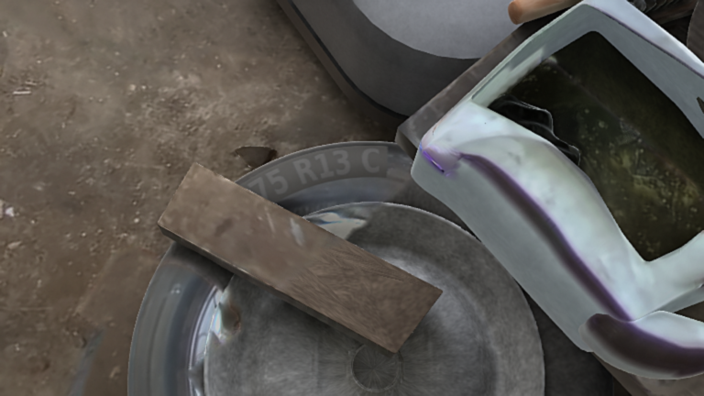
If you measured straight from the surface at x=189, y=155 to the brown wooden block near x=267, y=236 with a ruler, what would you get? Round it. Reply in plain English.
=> roughly 12 in
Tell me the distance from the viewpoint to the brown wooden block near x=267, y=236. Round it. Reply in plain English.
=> The camera is 37 in from the brown wooden block near x=267, y=236.
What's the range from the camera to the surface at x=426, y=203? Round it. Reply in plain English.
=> Maybe 39 in.
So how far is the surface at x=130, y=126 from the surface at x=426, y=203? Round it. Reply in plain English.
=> It's about 18 in.
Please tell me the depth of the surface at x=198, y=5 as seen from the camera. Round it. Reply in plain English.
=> 49 in from the camera.
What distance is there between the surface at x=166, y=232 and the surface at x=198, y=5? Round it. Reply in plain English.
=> They're about 18 in apart.
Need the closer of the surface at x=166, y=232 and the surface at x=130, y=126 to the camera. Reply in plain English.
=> The surface at x=166, y=232 is closer to the camera.
